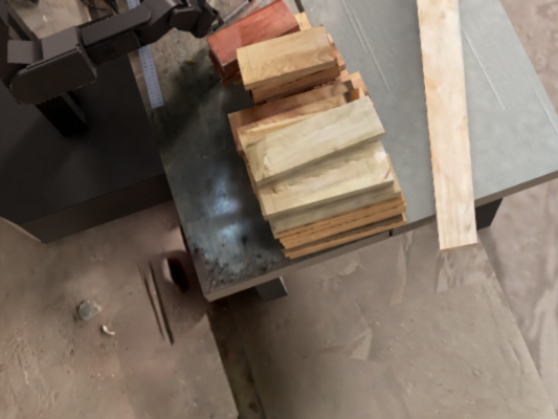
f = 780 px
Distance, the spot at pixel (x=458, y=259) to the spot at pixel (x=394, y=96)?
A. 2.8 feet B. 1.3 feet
A.
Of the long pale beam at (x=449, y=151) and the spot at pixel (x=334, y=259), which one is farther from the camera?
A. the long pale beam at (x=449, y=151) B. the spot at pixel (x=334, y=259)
B.
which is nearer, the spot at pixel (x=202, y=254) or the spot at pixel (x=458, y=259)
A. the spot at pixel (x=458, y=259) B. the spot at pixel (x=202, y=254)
B.
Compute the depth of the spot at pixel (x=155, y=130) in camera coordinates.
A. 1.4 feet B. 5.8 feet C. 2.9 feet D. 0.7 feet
B.
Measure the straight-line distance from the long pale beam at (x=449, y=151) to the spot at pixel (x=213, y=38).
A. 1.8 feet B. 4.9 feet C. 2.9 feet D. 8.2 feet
A.
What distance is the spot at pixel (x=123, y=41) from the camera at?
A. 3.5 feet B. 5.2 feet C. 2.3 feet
B.
